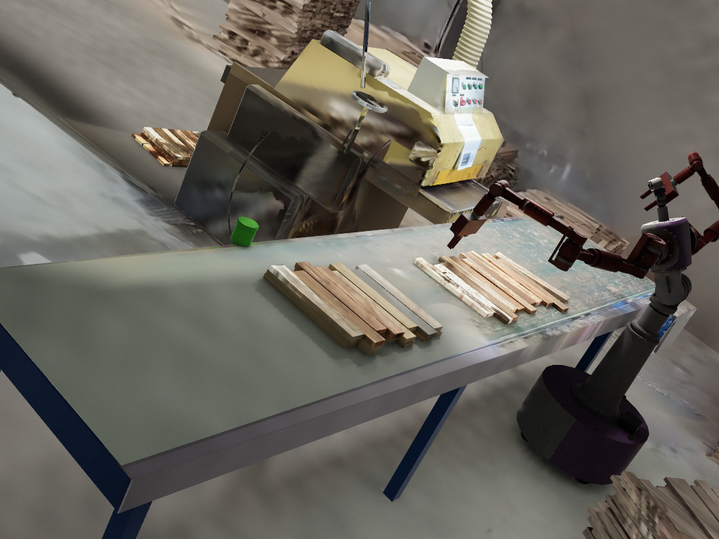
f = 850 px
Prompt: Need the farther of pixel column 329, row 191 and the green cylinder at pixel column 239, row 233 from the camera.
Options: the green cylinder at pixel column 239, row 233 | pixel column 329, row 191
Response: pixel column 329, row 191

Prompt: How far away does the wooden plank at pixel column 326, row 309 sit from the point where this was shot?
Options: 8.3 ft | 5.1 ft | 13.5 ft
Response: 8.3 ft

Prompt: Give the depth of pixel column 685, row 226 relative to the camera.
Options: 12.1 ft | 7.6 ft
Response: 12.1 ft

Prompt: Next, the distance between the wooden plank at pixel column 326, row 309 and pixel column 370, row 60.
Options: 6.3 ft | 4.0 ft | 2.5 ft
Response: 6.3 ft

